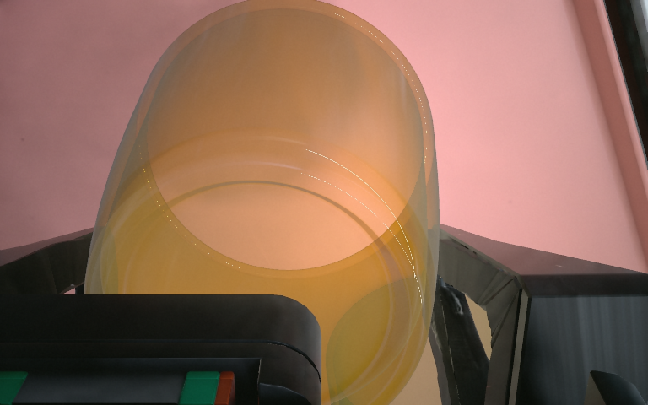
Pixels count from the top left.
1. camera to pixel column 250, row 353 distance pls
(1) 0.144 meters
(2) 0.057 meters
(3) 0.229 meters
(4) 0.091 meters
4
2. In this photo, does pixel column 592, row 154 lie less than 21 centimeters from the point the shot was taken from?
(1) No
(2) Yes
1
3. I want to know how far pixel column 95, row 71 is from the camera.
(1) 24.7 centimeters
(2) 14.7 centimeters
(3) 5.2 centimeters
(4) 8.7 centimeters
1
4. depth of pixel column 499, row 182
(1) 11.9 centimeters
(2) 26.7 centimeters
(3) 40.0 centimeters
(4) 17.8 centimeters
2
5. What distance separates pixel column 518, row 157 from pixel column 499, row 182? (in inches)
0.5 inches
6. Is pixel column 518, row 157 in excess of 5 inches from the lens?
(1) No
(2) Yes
2
